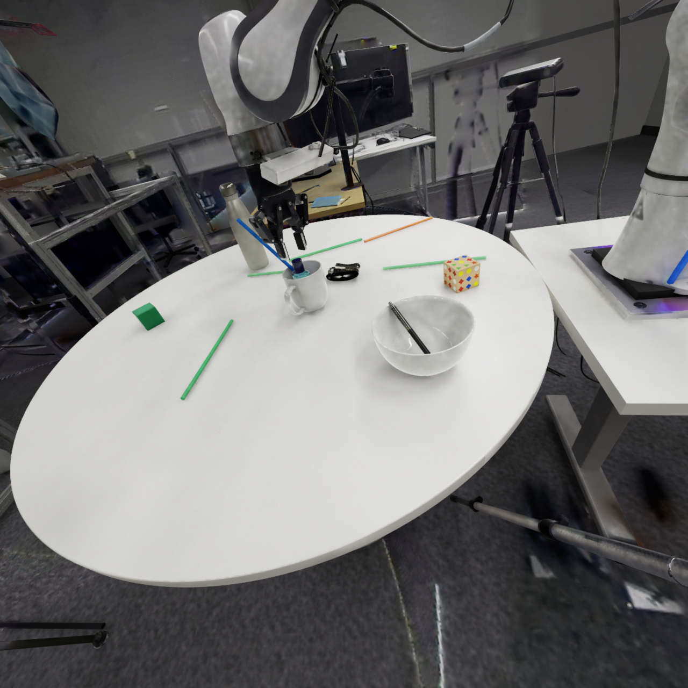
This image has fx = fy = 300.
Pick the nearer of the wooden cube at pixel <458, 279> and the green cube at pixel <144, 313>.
That would be the wooden cube.
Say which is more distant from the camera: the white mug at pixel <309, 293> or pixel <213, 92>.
Probably the white mug at pixel <309, 293>.
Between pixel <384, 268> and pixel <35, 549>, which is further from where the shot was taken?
Pixel <35, 549> is deeper.
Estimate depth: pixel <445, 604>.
It's about 828 mm away.
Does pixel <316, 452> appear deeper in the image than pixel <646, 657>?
No.
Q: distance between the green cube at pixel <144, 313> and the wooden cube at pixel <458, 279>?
About 779 mm apart.
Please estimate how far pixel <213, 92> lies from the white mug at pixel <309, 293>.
Somewhere around 362 mm.
